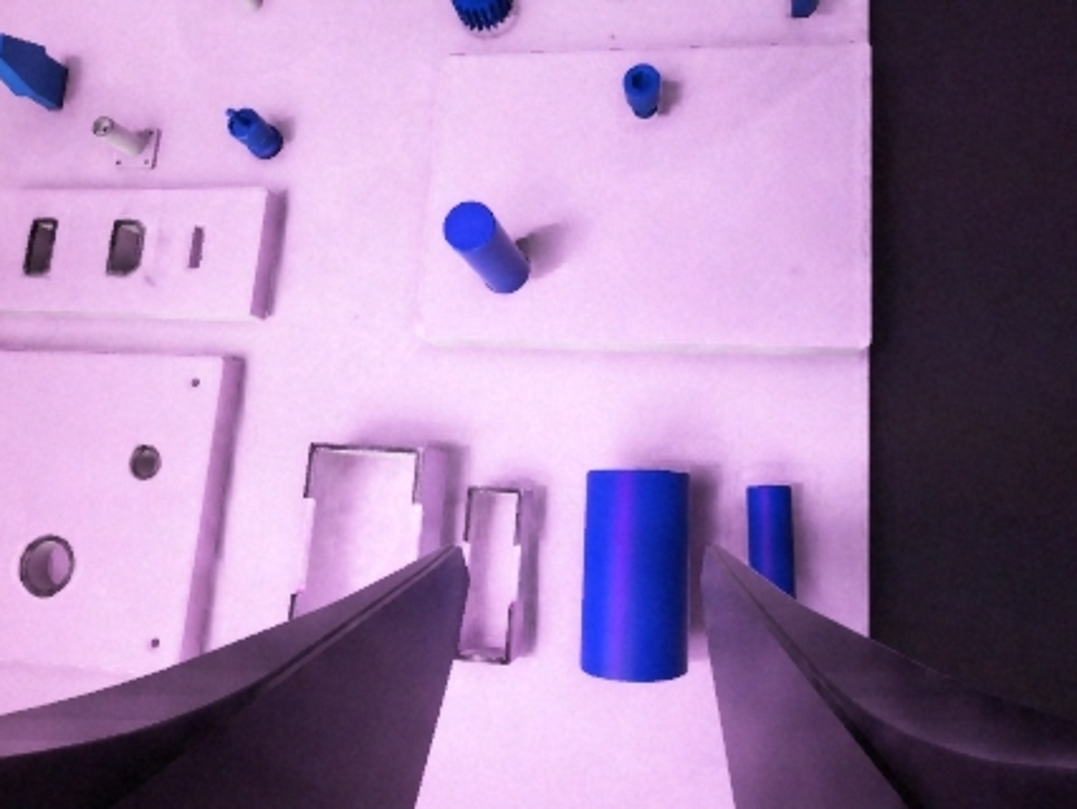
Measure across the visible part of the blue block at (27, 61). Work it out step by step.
Actual span ≈ 2.2 cm
Opposite edges: (12, 93), (36, 43)
Span in pixels = √((36 − 12)² + (93 − 43)²) = 55 px
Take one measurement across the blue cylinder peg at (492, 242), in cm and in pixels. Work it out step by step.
Actual span ≈ 1.5 cm
Opposite edges: (470, 265), (505, 230)
Span in pixels = √((505 − 470)² + (265 − 230)²) = 49 px
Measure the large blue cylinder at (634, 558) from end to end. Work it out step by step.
Actual span ≈ 5.8 cm
Opposite edges: (634, 468), (634, 681)
Span in pixels = 681 − 468 = 213 px
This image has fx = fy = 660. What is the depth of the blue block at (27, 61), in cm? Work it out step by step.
Depth = focal length × actual span ÷ span in pixels = 660 × 2.2 ÷ 55 = 26.4 cm
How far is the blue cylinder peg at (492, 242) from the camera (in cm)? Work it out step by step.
Depth = focal length × actual span ÷ span in pixels = 660 × 1.5 ÷ 49 = 20.2 cm
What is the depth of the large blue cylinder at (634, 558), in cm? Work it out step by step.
Depth = focal length × actual span ÷ span in pixels = 660 × 5.8 ÷ 213 = 18.0 cm
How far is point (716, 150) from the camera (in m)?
0.223
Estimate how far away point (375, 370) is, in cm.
24.0
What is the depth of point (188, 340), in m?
0.251
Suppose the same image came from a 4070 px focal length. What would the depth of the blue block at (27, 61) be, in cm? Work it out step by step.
Depth = focal length × actual span ÷ span in pixels = 4070 × 2.2 ÷ 55 = 162.8 cm
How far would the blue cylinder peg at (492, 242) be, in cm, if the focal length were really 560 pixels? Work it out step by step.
Depth = focal length × actual span ÷ span in pixels = 560 × 1.5 ÷ 49 = 17.1 cm
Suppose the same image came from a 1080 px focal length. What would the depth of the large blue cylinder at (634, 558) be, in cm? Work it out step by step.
Depth = focal length × actual span ÷ span in pixels = 1080 × 5.8 ÷ 213 = 29.4 cm
